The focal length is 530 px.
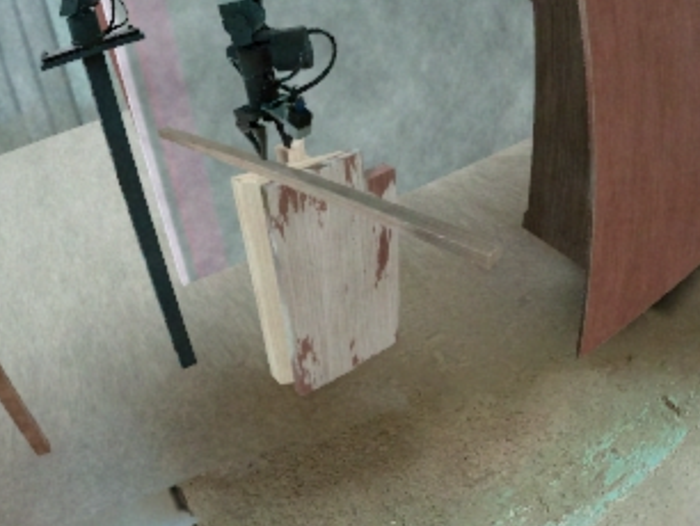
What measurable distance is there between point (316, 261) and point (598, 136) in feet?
2.11

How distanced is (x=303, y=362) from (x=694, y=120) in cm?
120.4

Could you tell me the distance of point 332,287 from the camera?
44.93 inches

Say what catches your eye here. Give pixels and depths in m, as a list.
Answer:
- paint-peeled wooden plank (339, 305): 1.181 m
- red wooden board (639, 19): 0.985 m
- brown wooden stick (442, 232): 0.716 m

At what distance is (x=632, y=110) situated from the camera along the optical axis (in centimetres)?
105.6

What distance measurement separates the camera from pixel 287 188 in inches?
37.62

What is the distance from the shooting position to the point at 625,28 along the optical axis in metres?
0.97

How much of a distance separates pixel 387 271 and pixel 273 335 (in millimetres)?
298

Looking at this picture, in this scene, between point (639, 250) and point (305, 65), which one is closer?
point (305, 65)

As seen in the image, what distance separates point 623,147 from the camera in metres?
1.07

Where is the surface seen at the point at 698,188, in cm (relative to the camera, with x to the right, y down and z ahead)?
(104.0, -18.1, 134.4)

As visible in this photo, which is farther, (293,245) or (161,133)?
(161,133)

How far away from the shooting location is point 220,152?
106.2 cm

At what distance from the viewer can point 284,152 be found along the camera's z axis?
101.6cm

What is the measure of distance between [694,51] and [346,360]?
120.6 cm

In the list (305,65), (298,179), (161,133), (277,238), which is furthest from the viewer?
(161,133)

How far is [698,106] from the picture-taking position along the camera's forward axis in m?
1.22

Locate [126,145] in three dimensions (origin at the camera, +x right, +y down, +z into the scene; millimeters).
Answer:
(-445, -238, 987)
